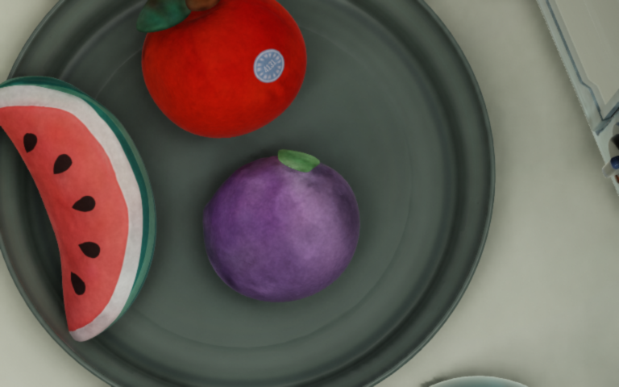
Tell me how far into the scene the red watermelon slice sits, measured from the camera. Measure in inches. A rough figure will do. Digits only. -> 39
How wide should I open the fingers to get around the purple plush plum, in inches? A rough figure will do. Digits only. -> 3
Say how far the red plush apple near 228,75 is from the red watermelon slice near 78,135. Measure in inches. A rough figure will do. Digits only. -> 3
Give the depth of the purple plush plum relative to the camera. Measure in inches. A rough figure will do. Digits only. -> 39
